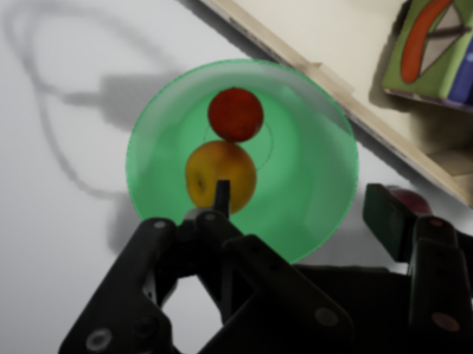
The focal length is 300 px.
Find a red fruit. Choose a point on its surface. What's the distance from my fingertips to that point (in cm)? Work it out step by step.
Where the fingertips would meet: at (294, 191), depth ~ 16.8 cm
Red fruit: at (243, 114), depth ~ 22.4 cm
Ahead = object depth - fingertip depth = 22.4 - 16.8 = 5.6 cm
Right of the fingertips ~ -2.3 cm
Down from the fingertips ~ -4.8 cm
Total distance = sqrt(ahead**2 + right**2 + down**2) = sqrt(5.6**2 + (-2.3)**2 + (-4.8)**2) = 7.7 cm
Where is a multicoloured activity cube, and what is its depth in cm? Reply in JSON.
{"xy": [432, 43], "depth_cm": 19.6}
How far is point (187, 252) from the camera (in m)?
0.11
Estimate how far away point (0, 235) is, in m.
0.32
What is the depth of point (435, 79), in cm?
18.7
